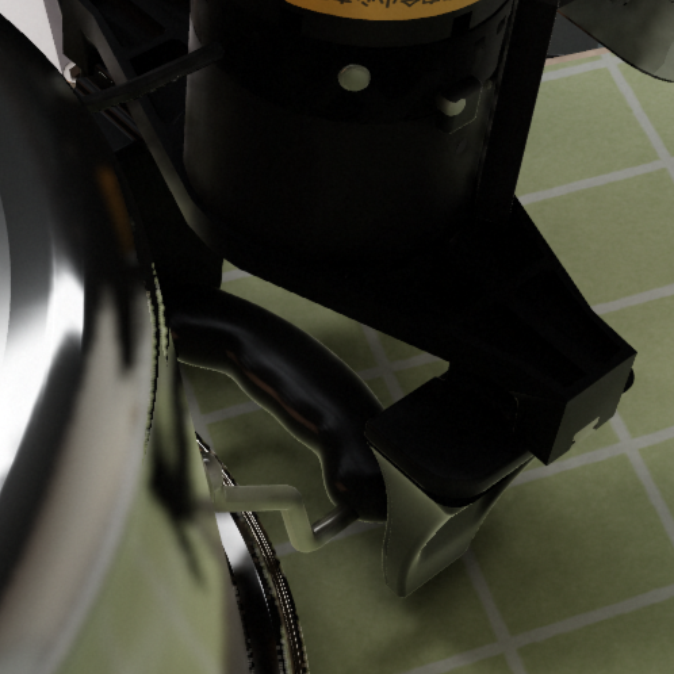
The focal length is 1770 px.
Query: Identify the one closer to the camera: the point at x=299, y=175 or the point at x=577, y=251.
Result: the point at x=299, y=175
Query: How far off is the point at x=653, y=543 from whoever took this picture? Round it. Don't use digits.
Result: forty centimetres
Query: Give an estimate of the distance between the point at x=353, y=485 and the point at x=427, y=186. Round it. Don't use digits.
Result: eight centimetres
